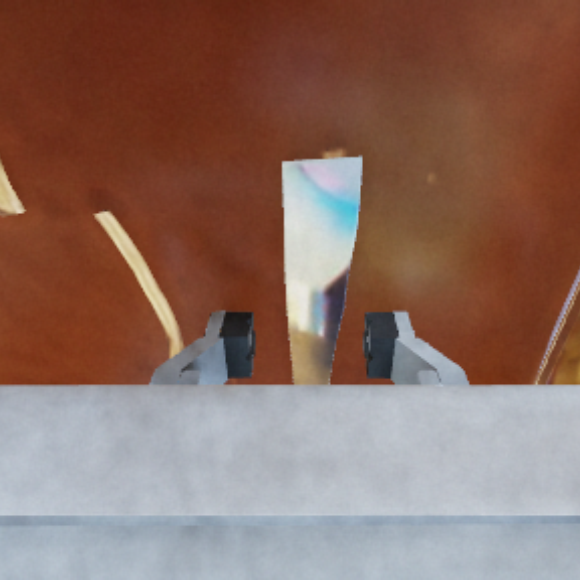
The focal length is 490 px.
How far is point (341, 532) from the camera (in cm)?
9.6
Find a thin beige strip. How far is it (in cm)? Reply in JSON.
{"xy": [135, 260], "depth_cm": 16.7}
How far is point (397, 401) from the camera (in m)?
0.121
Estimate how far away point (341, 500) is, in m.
0.099
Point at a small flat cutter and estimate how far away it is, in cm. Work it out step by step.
Position in the image: (317, 282)
Edge pixels: (285, 270), (348, 270)
Size in pixels = 348 - 285 = 63 px
True size ≈ 2.1 cm
Depth = focal length * true size / size in pixels = 490 * 2.1 / 63 = 16.3 cm
